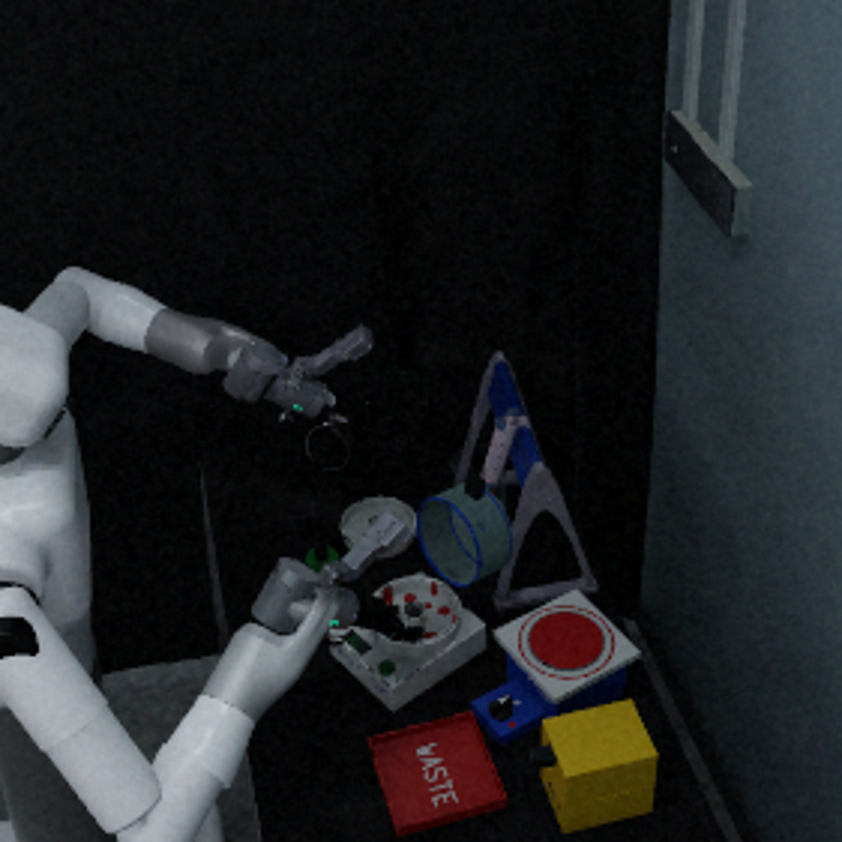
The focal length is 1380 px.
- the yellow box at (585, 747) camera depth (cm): 180
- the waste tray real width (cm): 16
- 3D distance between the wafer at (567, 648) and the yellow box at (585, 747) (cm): 19
